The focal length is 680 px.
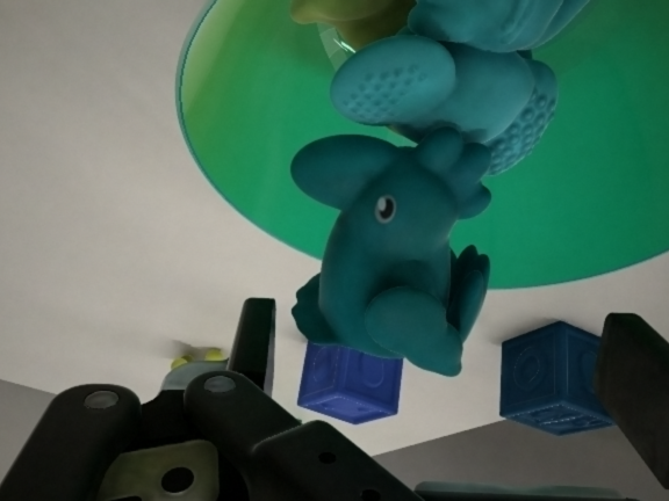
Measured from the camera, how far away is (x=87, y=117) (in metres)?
0.324

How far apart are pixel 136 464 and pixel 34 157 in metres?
0.297

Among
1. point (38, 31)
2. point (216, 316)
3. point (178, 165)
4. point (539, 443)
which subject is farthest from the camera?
point (539, 443)

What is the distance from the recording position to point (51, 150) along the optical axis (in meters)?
0.353

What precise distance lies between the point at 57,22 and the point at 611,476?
114.9cm

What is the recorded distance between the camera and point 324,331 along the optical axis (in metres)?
0.213

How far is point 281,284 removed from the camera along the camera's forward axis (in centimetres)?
45.3

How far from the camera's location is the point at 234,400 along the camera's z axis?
0.109 meters

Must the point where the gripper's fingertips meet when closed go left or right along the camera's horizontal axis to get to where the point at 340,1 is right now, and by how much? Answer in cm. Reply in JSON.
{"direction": "left", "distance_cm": 2.2}

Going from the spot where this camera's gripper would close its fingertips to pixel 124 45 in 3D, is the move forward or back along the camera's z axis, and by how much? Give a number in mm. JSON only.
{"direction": "forward", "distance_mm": 107}

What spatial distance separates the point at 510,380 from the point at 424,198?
307 mm

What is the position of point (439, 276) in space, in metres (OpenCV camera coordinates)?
(0.031, 0.008, 0.202)

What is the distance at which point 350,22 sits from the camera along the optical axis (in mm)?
207

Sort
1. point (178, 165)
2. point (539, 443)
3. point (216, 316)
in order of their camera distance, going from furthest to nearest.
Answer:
point (539, 443)
point (216, 316)
point (178, 165)

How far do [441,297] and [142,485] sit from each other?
11.8 cm

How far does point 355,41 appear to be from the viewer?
0.212 m

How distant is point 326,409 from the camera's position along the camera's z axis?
50.7 cm

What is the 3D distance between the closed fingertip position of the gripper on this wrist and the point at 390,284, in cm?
2.4

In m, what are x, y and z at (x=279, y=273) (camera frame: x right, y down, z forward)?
(-0.036, 0.015, 0.439)

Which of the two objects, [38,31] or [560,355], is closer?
[38,31]

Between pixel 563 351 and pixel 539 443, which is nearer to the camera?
pixel 563 351

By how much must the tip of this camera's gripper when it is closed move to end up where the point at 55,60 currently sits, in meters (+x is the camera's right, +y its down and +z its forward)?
(-0.145, -0.100, 0.121)

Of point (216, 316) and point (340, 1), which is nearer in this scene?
point (340, 1)

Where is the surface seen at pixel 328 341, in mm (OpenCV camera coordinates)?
(-2, 28, 211)

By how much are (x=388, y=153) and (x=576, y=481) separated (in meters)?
1.075

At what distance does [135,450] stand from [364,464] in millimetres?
39

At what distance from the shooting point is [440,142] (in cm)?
18.4
